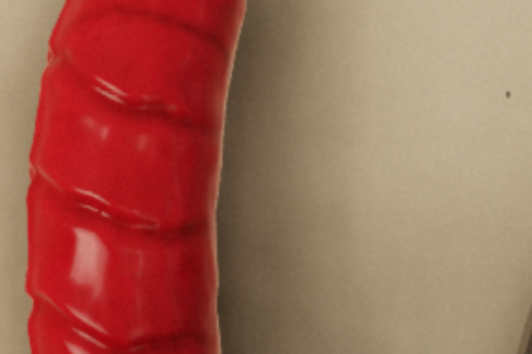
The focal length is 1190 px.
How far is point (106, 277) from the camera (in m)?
0.163
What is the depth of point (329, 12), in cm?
19.6
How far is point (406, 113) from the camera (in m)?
0.194
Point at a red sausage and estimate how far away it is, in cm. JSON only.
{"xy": [134, 245], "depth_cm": 16.3}
